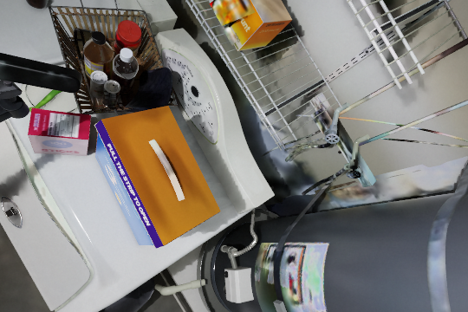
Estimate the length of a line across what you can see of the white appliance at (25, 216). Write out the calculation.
Physical span ≈ 11.6 cm
Edges: (4, 229), (44, 206)
Apparent span = √((44 − 4)² + (229 − 206)²) = 46 px
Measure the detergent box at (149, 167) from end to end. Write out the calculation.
Physical span ≈ 28.2 cm
Edges: (123, 114), (182, 234)
Apparent span = √((182 − 123)² + (234 − 114)²) = 134 px
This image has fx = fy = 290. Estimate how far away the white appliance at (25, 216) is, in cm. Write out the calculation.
Distance from the camera = focal length × physical span / apparent span = 290 × 11.6 / 46 = 73.1 cm
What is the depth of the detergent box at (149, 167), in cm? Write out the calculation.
Distance from the camera = focal length × physical span / apparent span = 290 × 28.2 / 134 = 61.0 cm
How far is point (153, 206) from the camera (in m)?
0.59
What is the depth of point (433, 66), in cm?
75.1
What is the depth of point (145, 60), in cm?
94.5
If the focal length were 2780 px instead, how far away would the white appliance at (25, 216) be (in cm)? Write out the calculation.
Distance from the camera = focal length × physical span / apparent span = 2780 × 11.6 / 46 = 701.0 cm
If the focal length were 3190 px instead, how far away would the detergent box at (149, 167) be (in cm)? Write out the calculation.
Distance from the camera = focal length × physical span / apparent span = 3190 × 28.2 / 134 = 671.3 cm
